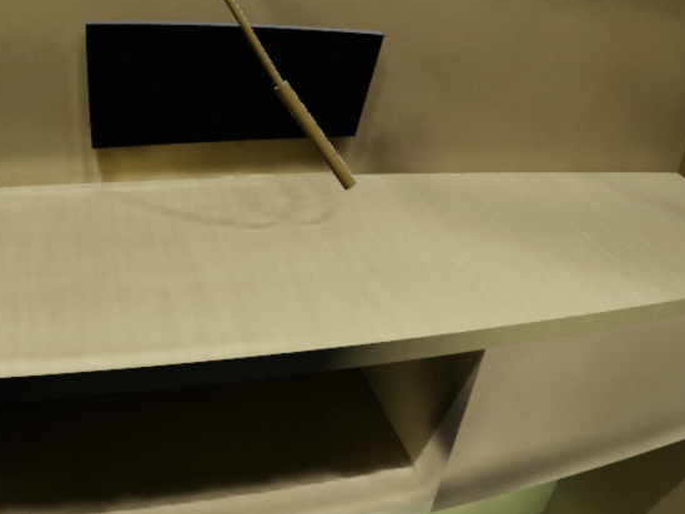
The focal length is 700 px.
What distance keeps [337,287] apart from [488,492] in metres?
0.241

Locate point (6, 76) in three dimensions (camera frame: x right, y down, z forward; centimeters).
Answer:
(-25.2, -13.4, 47.3)

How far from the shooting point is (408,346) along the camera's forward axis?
1.417ft

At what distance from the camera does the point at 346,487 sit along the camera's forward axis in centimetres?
54.2

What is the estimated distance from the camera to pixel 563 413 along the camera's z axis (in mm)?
539

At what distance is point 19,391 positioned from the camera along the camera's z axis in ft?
1.154

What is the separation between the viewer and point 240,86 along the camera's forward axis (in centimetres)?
52.9

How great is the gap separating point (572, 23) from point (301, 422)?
445 mm

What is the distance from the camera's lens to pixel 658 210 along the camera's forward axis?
665 millimetres

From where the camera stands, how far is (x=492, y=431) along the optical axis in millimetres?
515

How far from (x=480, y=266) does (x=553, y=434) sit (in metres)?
0.161

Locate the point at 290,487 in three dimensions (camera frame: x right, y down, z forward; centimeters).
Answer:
(-4.2, 18.2, 53.4)

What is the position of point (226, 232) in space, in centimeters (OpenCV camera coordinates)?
(-8.5, -1.8, 50.7)

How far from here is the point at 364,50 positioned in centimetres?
54.7

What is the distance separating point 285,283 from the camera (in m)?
0.461
